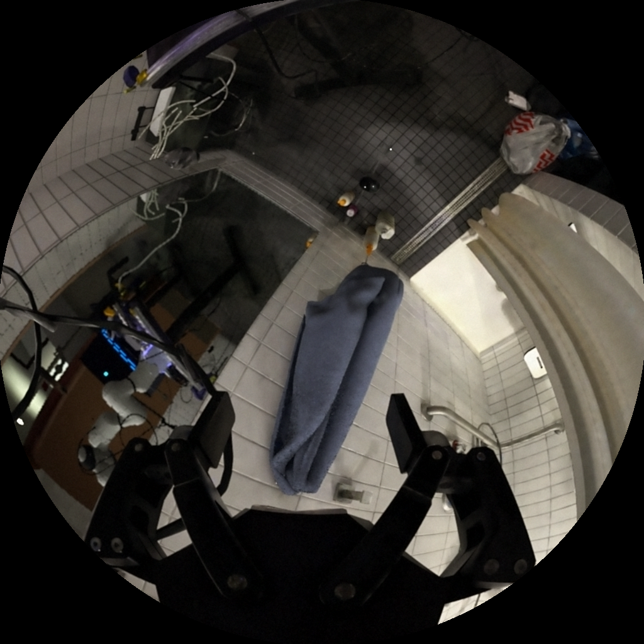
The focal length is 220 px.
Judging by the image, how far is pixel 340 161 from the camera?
3.125ft

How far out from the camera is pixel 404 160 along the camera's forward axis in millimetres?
860

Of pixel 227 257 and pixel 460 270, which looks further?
pixel 460 270

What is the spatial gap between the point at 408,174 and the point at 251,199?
0.779 meters

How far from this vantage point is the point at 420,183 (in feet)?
3.002

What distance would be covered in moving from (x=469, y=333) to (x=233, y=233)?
1662mm

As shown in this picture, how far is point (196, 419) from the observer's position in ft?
1.177

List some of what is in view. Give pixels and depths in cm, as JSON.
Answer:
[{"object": "towel", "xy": [359, 326], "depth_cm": 52.6}]

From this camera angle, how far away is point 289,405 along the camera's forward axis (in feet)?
1.551

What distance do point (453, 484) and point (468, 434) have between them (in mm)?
1164

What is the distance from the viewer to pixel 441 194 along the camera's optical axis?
3.004ft

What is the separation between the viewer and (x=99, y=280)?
1.092 feet

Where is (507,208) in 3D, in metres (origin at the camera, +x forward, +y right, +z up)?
(0.699, 0.874, 0.536)

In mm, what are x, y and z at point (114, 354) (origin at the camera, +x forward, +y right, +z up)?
(306, -413, -64)

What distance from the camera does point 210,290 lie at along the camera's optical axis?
51.3 cm

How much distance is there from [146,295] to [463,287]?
156.7cm

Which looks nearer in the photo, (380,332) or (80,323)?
(80,323)

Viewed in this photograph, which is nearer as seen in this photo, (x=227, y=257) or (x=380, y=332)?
(x=380, y=332)
